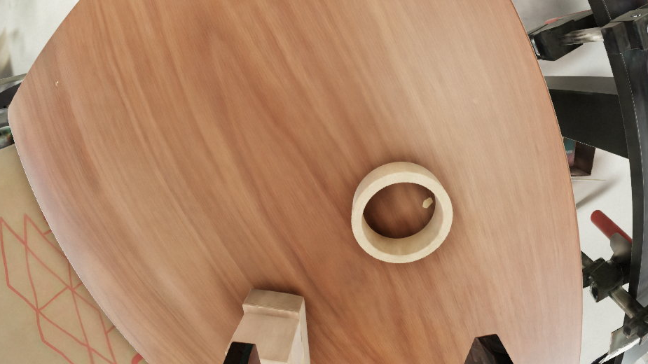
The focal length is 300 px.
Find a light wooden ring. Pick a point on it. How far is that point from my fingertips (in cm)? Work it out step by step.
Where the fingertips would meet: at (364, 351), depth ≈ 7.9 cm
Light wooden ring: at (436, 229), depth ≈ 11.7 cm
Ahead = object depth − fingertip depth = 11.7 − 7.9 = 3.8 cm
Right of the fingertips ≈ 3.2 cm
Down from the fingertips ≈ -2.9 cm
Straight-line distance = √(ahead² + right² + down²) = √(3.8² + 3.2² + (-2.9)²) = 5.8 cm
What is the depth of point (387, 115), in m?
0.122
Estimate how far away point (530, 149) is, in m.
0.119
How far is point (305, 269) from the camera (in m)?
0.140
